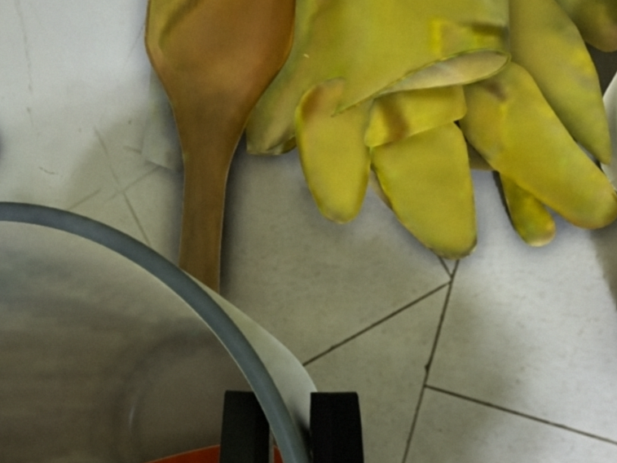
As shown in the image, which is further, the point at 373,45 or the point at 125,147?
the point at 125,147

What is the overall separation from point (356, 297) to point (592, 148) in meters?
0.109

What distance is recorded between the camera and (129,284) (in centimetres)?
15.4

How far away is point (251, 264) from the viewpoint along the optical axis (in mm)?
335

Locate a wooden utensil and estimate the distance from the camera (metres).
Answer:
(210, 20), 0.344 metres

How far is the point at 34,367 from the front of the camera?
17.3 cm

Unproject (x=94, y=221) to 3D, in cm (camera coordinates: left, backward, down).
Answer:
(3.0, -10.8, -0.1)

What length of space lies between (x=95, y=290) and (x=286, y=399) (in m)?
0.067

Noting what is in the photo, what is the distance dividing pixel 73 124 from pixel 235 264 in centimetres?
10.5

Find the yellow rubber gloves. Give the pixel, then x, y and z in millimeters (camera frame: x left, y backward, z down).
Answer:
[415,55], at (-37, -276, -62)

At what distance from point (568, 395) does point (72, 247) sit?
0.235 meters

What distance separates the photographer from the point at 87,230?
0.108 meters

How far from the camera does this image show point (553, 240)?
31.2 centimetres

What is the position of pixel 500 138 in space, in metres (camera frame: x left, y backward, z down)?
(-0.069, -0.281, -0.033)

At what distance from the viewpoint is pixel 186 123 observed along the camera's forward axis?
0.333 meters

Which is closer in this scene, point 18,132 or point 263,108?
point 263,108

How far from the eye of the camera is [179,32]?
13.56 inches

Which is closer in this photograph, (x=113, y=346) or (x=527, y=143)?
(x=113, y=346)

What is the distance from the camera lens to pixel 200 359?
0.662 ft
